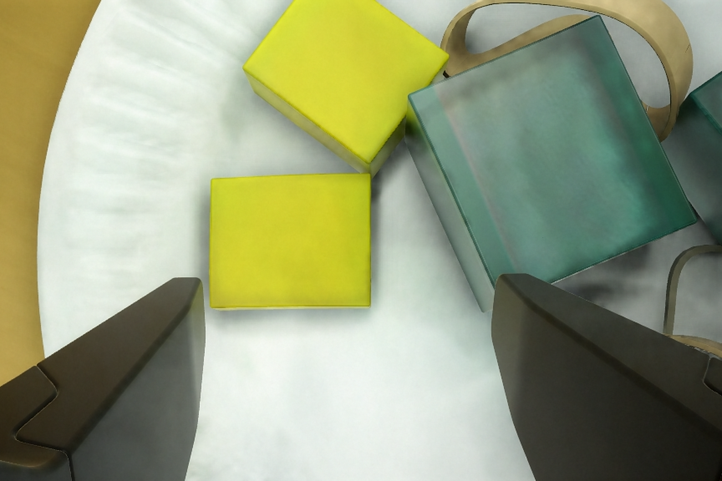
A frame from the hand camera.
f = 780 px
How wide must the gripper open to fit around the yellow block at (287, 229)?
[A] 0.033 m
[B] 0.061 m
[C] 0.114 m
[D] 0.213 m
A
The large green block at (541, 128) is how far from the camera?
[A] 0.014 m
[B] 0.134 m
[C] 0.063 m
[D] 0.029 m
B
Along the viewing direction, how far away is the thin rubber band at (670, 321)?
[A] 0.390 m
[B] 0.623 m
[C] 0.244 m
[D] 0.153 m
D
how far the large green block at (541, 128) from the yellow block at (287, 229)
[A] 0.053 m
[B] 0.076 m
A
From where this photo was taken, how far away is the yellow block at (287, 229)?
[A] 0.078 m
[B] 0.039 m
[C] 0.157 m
C
